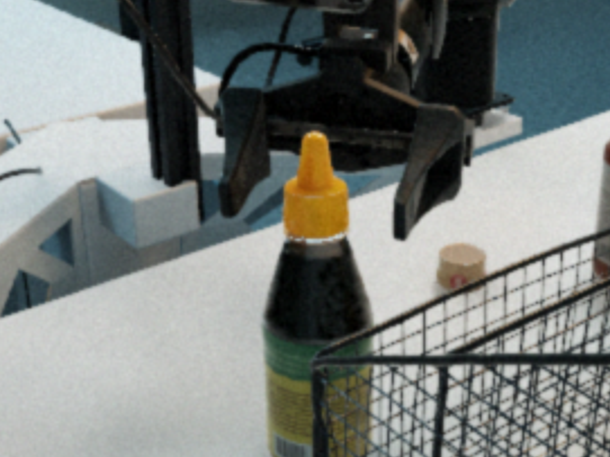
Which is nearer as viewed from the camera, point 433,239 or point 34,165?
point 433,239

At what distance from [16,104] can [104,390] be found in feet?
1.63

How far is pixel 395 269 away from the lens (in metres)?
0.73

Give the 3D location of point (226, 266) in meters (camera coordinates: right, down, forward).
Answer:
(-0.056, 0.027, 0.741)

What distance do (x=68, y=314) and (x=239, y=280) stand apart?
0.386 ft

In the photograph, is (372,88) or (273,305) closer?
(273,305)

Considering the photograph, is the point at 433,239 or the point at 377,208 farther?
the point at 377,208

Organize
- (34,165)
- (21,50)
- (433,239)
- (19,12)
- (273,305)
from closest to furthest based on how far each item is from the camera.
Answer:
(273,305)
(433,239)
(34,165)
(21,50)
(19,12)

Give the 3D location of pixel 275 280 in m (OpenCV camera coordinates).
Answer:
(-0.014, 0.025, 0.496)

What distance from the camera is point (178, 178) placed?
0.83m

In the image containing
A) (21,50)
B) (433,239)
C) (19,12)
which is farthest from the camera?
(19,12)

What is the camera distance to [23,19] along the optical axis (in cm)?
132.0

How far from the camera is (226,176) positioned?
50.9cm

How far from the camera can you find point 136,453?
55.4cm

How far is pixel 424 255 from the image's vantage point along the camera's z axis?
750 mm

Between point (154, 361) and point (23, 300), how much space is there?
0.74 meters

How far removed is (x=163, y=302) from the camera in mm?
696

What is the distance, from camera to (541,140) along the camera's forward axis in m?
0.95

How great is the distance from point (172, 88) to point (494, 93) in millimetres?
313

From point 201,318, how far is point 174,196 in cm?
18.2

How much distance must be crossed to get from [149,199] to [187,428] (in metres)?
0.29

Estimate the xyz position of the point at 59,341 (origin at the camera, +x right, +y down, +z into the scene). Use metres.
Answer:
(-0.154, 0.071, 0.656)

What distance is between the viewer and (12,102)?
1027 millimetres
